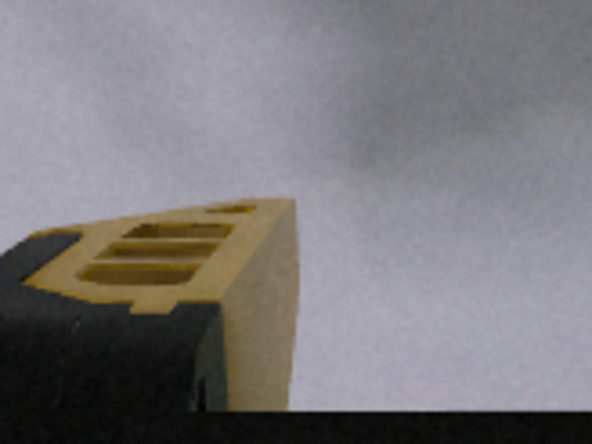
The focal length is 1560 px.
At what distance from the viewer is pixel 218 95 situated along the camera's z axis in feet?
0.854

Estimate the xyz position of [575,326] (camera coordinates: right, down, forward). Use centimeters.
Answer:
(5.6, 2.1, 31.3)

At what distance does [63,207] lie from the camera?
280mm

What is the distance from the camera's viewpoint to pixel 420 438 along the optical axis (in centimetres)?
11.0

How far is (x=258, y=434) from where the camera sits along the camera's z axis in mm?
111

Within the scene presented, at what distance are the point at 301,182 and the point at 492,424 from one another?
168 mm

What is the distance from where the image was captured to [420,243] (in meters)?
0.291

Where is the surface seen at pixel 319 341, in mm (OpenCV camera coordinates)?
(5, 24, 314)

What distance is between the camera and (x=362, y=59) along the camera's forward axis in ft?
0.836

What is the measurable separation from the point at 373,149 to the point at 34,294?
140 mm

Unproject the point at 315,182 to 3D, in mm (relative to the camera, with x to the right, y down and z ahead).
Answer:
(4, -7, 277)

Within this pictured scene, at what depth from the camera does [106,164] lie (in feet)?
0.893

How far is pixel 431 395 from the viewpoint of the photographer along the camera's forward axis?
0.330 metres

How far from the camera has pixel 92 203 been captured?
0.919ft
